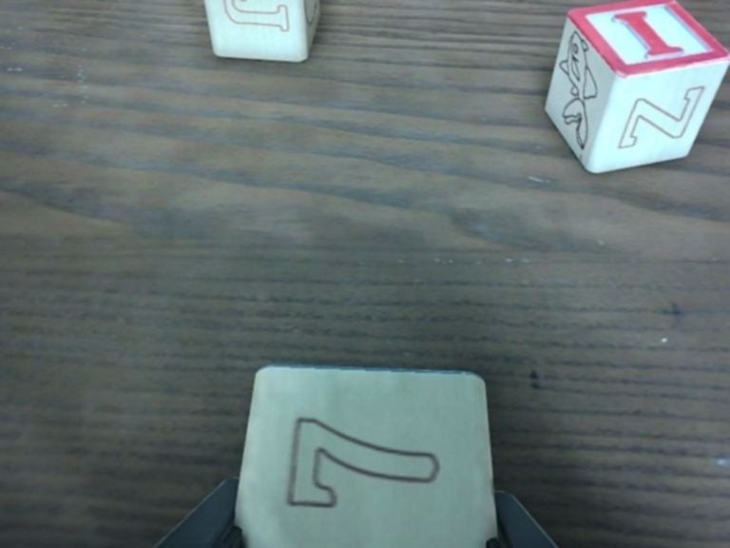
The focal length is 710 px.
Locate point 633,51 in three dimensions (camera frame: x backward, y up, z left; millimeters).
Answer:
(-171, 54, -65)

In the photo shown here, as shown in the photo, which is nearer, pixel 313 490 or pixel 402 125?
pixel 313 490

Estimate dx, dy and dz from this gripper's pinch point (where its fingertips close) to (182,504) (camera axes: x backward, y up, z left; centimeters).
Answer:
(-3.3, -0.9, 3.3)

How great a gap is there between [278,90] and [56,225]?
0.075 m

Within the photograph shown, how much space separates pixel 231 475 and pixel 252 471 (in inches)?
2.11

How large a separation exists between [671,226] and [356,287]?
0.262 ft

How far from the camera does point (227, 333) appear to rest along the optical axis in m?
0.153

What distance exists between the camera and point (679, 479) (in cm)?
13.3

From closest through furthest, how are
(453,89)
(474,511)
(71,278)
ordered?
(474,511) → (71,278) → (453,89)

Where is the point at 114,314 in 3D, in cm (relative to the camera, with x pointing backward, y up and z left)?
(-15.7, -0.9, 5.5)

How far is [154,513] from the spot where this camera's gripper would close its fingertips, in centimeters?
5.1

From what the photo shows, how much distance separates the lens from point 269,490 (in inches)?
3.18

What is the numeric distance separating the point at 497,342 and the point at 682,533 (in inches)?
1.95

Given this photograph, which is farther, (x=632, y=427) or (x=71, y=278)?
(x=71, y=278)

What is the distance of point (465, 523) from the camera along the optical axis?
0.079m

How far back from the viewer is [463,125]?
20.0 cm

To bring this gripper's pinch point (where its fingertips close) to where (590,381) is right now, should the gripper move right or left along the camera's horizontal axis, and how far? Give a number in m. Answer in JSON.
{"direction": "right", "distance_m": 0.046}

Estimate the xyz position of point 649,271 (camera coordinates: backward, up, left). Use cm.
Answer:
(-16.5, 0.1, -6.6)

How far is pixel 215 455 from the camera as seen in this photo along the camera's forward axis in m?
0.135

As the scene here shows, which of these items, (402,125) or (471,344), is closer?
(471,344)

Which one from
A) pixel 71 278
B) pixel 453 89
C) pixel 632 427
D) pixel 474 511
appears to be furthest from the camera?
pixel 453 89

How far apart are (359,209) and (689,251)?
0.263ft

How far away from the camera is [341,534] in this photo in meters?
0.078

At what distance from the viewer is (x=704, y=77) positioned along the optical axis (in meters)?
0.169

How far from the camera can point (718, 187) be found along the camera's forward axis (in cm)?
18.4

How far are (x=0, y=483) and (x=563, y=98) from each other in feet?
0.525
